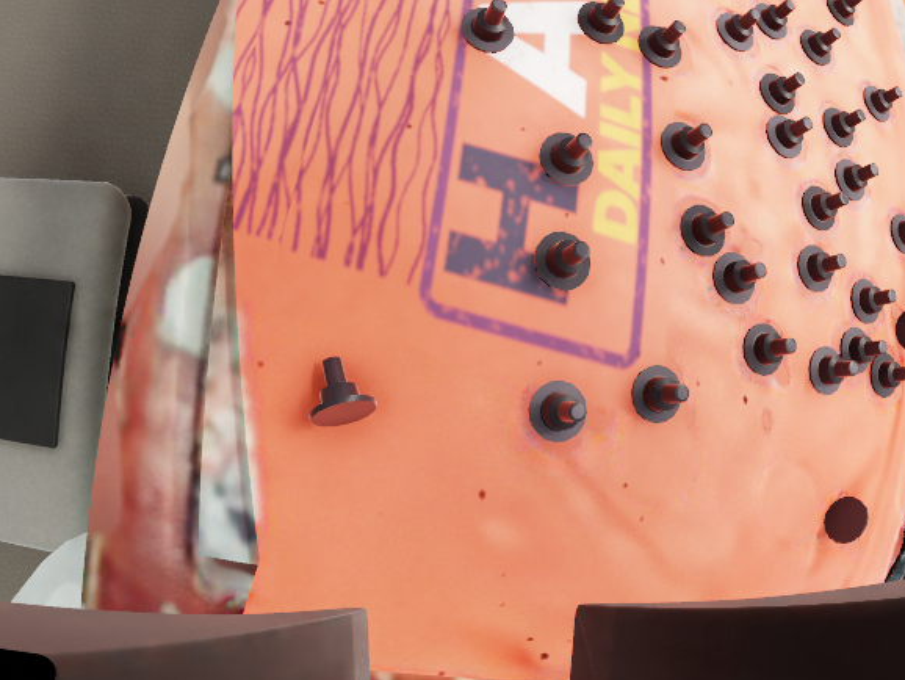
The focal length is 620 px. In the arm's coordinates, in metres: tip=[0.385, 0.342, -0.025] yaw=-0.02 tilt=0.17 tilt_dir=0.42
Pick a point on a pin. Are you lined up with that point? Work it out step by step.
Pin: at (555, 415)
Where the gripper would land: (408, 547)
Error right in the image ≈ 0.031 m
Error up in the image ≈ 0.030 m
Image right, in the arm's axes = (cos(yaw), sin(yaw)) = (cos(-0.02), sin(-0.02)) = (1.000, -0.020)
Image up, in the arm's axes = (-sin(yaw), cos(yaw)) = (0.020, 1.000)
Move = error right × image right + error up × image up = 0.031 × (1.000, -0.020) + 0.030 × (0.020, 1.000) = (0.032, 0.029) m
New position = tip + move = (0.385, 0.342) + (0.032, 0.029) = (0.417, 0.371) m
Distance to move = √(0.032² + 0.029²) = 0.043 m
Lined up (within 0.02 m)? 0.043 ≥ 0.02, so no
